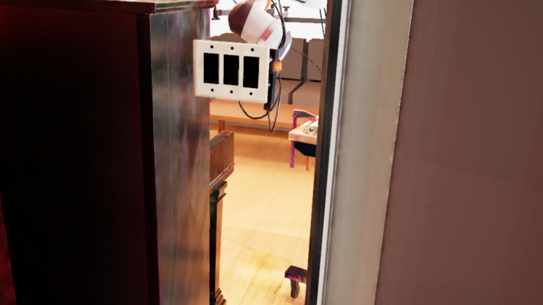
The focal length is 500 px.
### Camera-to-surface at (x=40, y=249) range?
Estimated at 146 centimeters.

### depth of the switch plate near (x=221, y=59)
110 centimeters or so.

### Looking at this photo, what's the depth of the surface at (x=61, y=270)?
About 146 centimeters.

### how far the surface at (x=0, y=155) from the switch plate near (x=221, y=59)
Looks like 74 centimeters.

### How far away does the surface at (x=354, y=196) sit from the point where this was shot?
106 centimeters, roughly.

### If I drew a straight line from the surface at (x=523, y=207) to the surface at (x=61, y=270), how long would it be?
Straight line: 123 centimeters.

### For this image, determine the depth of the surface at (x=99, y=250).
Depth: 140 centimeters.

